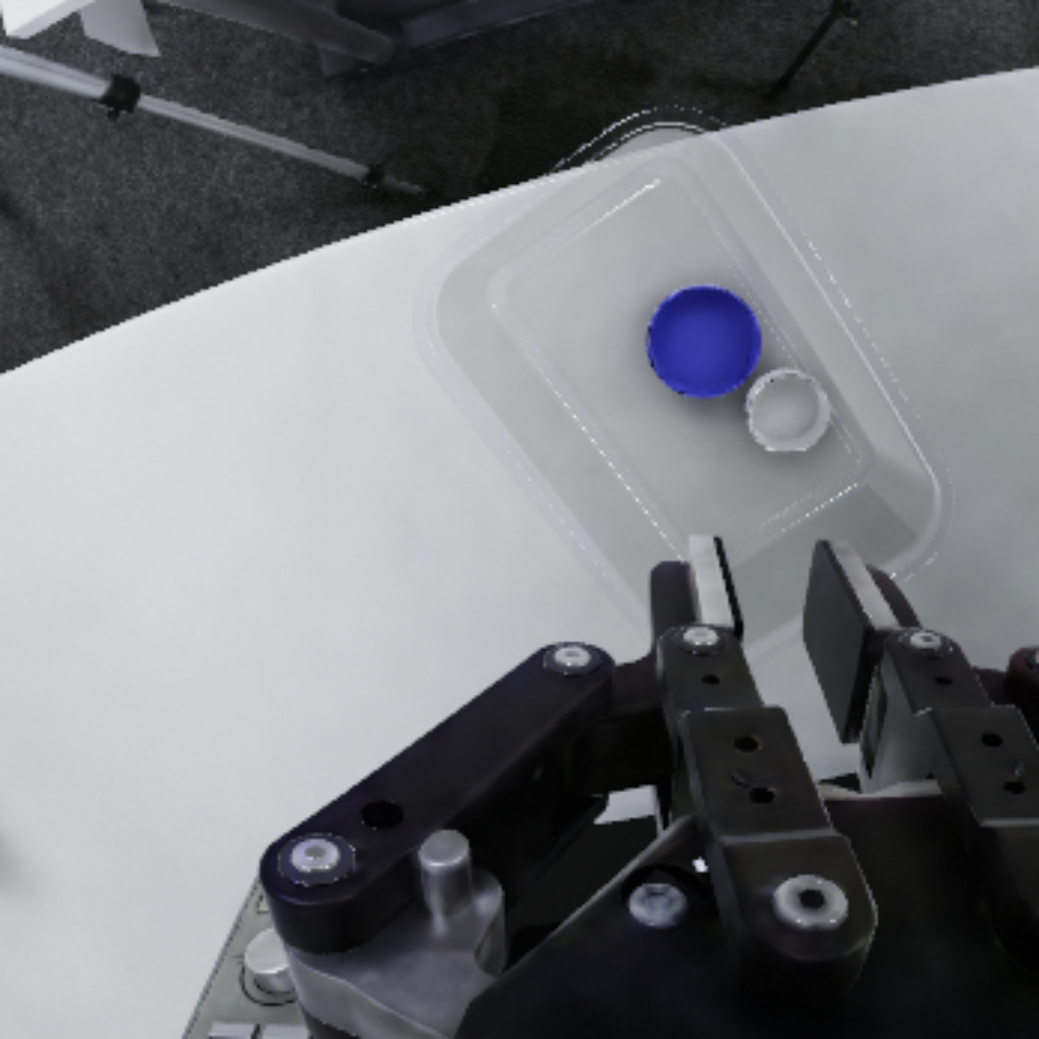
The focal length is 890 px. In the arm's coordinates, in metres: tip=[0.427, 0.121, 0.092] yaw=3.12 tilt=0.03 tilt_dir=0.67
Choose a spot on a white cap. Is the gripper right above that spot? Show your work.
White cap: pixel (786, 419)
Going straight down, the gripper lands at: (700, 378)
Gap right in the picture ≈ 0.032 m
Gap up in the picture ≈ -0.013 m
Picture right, in the arm's axes = (cos(yaw), sin(yaw)) = (cos(3.12), sin(3.12)) = (-1.000, 0.022)
Picture up, in the arm's axes = (-sin(yaw), cos(yaw)) = (-0.022, -1.000)
Move = gap right × picture right + gap up × picture up = 0.032 × (-1.000, 0.022) + (-0.013) × (-0.022, -1.000) = (-0.032, 0.014) m
Target = tip + move = (0.427, 0.121) + (-0.032, 0.014) = (0.395, 0.135) m
Length of the move = √((-0.032)² + 0.014²) = 0.035 m
Lined up (within 0.02 m)? 0.035 ≥ 0.02, so no
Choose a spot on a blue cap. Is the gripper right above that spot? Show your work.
Blue cap: pixel (682, 338)
Going straight down, the gripper lands at: (700, 378)
Gap right in the picture ≈ -0.008 m
Gap up in the picture ≈ 0.015 m
Picture right, in the arm's axes = (cos(yaw), sin(yaw)) = (cos(3.12), sin(3.12)) = (-1.000, 0.022)
Picture up, in the arm's axes = (-sin(yaw), cos(yaw)) = (-0.022, -1.000)
Move = gap right × picture right + gap up × picture up = -0.008 × (-1.000, 0.022) + 0.015 × (-0.022, -1.000) = (0.008, -0.015) m
Target = tip + move = (0.427, 0.121) + (0.008, -0.015) = (0.435, 0.106) m
Length of the move = √(0.008² + (-0.015)²) = 0.017 m
Lined up (within 0.02 m)? 0.017 < 0.02, so yes
